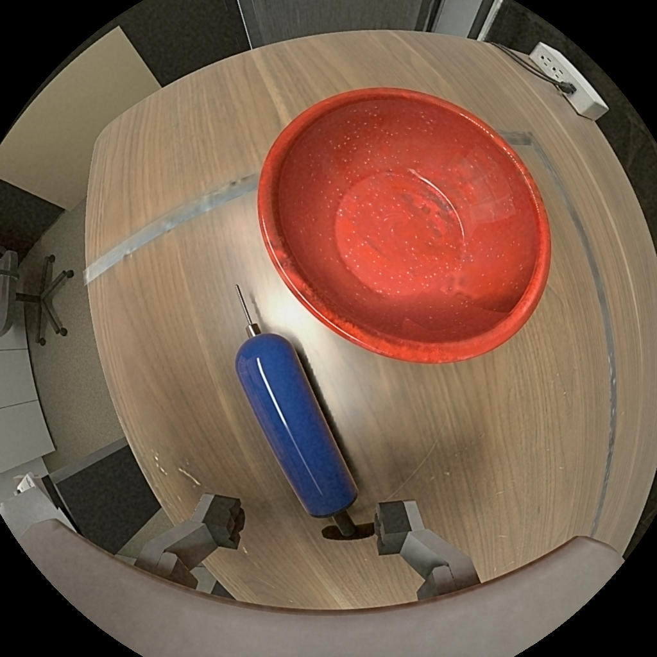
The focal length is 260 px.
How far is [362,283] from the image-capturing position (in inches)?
6.05

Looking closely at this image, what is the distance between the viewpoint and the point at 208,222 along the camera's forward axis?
161 mm

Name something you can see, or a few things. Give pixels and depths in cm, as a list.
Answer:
- red bowl (368, 185): 15.7 cm
- blue air pump (301, 442): 12.3 cm

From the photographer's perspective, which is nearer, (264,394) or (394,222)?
(264,394)

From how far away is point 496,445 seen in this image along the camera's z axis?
6.18 inches

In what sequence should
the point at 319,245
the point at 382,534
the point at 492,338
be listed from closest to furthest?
the point at 382,534 < the point at 492,338 < the point at 319,245

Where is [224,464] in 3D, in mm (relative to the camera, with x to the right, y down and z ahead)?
(-75, 98, 159)

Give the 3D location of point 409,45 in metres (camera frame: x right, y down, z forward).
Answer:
(0.096, -0.334, 0.163)

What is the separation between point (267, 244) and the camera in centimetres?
10.5

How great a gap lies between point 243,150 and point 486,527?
381 mm

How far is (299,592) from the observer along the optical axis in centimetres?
15.7

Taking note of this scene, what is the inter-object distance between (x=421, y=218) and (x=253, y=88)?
202 millimetres

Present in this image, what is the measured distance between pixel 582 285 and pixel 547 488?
19.9cm

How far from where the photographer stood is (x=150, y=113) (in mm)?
164

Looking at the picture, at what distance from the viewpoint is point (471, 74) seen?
161 mm

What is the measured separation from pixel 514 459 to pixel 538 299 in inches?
5.54

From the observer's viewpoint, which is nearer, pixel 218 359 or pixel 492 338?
pixel 492 338

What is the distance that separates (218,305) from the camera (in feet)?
0.526
